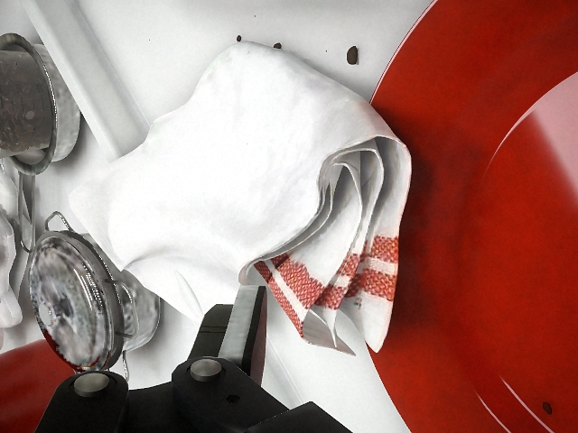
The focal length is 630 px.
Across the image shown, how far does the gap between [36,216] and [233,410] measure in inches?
18.52

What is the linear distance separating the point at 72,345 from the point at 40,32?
0.203m

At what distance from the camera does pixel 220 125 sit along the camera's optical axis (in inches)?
12.77

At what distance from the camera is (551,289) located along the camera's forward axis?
245mm

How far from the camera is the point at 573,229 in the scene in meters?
0.235

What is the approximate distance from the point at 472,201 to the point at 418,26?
74mm

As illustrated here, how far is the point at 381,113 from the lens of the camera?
0.256 meters

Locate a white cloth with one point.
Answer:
(326, 193)

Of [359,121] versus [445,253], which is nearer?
[359,121]

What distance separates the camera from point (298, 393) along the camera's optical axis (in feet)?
1.171

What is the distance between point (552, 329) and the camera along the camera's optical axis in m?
0.248

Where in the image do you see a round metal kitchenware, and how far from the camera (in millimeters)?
(80,325), 404 millimeters

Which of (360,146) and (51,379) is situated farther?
(51,379)

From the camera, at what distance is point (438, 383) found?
27.3 centimetres

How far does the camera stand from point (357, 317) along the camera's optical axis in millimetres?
262

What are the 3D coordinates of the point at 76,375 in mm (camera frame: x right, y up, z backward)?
(-37, -28, -110)

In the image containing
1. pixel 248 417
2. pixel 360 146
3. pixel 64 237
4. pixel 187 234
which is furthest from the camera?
pixel 64 237

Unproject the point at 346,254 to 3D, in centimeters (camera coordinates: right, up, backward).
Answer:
(2.2, -1.5, -24.4)

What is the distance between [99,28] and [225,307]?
0.315 metres
